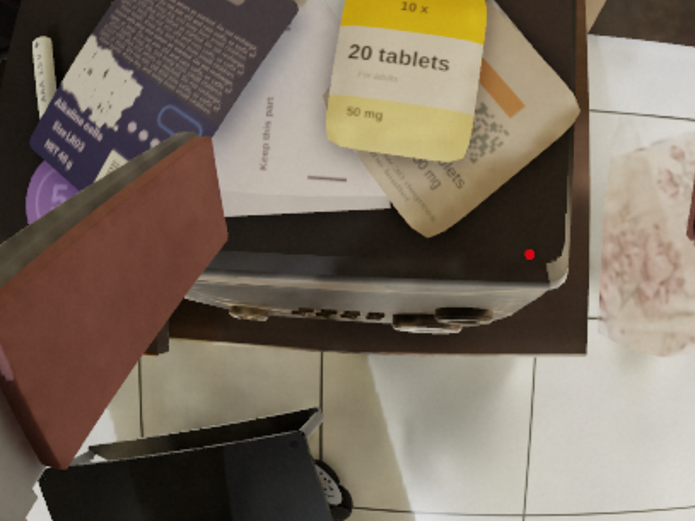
Please report the distance between the lens and the white sheet located at column 262, row 205. A rough figure will do.
Answer: 23 cm.
Figure out whether the blue battery packet located at column 144, row 82 or point column 255, row 422 is nearer the camera.
Answer: the blue battery packet located at column 144, row 82
Point column 689, row 258 or the white battery located at column 45, row 62: which one is farther away from the camera?
Answer: Point column 689, row 258 is further.
What depth would a depth sensor at the camera report for point column 35, row 87? A rough figure will do.
Answer: The camera is 26 cm from point column 35, row 87.
Give the depth of the yellow medicine packet located at column 427, row 55 relative to the camera. A rough figure will do.
Answer: Close to 21 cm.
hey which is further back, point column 385, row 482 or point column 108, row 28
Answer: Point column 385, row 482 lies farther out.
So how far away from us is point column 294, row 460 in this picture? A rough figure will do.
Answer: Point column 294, row 460 sits about 86 cm away.
Estimate how far from the lens point column 478, row 23 is. A rough figure will do.
Answer: The camera is 21 cm from point column 478, row 23.
